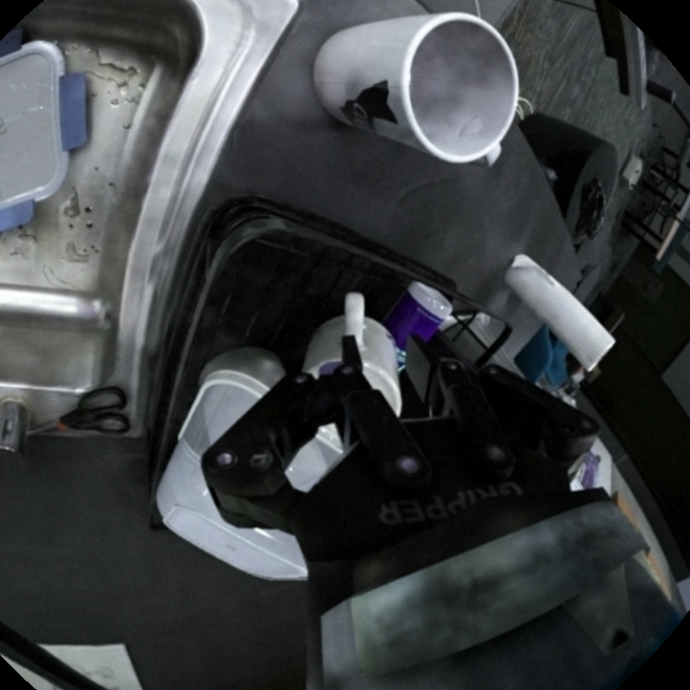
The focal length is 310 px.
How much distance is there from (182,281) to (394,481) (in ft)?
0.594

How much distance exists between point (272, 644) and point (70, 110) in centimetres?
64.7

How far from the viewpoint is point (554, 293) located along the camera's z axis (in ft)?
1.282

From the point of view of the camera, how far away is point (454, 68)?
0.138 meters

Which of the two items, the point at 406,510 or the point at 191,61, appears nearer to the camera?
the point at 406,510

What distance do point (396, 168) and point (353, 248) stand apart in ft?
0.529

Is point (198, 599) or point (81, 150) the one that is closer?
point (81, 150)

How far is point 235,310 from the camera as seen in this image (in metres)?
0.259

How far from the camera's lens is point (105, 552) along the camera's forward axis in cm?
24.0

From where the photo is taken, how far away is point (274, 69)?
143 millimetres

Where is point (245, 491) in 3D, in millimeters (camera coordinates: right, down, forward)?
(-26, 39, 72)

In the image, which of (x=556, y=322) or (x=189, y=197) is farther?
(x=556, y=322)

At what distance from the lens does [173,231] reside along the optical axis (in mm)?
192

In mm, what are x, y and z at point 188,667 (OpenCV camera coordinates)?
(-177, 384, 184)

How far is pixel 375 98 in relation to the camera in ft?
0.392

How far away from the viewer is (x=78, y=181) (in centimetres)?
20.4
